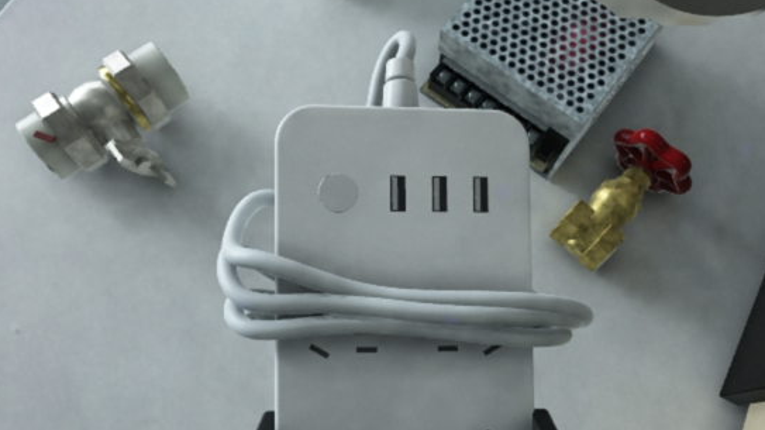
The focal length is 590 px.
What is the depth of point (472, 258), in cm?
19.3
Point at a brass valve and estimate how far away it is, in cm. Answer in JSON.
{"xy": [595, 230], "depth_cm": 32.0}
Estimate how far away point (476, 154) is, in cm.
19.4
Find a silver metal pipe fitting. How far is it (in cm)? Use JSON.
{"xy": [147, 88], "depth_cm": 32.1}
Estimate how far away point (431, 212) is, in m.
0.192
